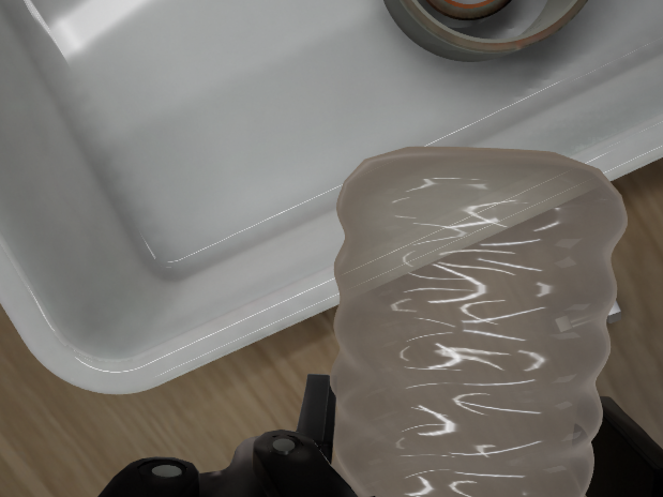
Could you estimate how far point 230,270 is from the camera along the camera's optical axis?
284 millimetres

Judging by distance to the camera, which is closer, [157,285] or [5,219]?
[5,219]

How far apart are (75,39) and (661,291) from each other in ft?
1.030

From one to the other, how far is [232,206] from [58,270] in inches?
3.69

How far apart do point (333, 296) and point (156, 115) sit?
0.143 metres

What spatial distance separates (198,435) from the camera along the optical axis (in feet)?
1.121

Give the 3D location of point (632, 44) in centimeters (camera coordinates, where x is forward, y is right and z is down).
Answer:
(29.1, 14.0, -9.5)

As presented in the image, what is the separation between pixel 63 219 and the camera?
26.2 cm

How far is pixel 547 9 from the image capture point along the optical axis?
0.278 m

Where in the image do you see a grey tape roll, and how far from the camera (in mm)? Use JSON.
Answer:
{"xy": [559, 17], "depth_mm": 243}

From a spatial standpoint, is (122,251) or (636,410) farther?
(636,410)

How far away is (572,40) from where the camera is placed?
0.958 ft

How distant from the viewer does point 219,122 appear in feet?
0.997

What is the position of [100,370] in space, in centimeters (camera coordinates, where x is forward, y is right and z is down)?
(23.0, -8.5, 4.4)

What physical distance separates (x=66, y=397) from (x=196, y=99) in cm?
17.5

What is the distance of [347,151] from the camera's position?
30.5 cm

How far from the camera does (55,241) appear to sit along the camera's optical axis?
0.250m

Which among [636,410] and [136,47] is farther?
[636,410]
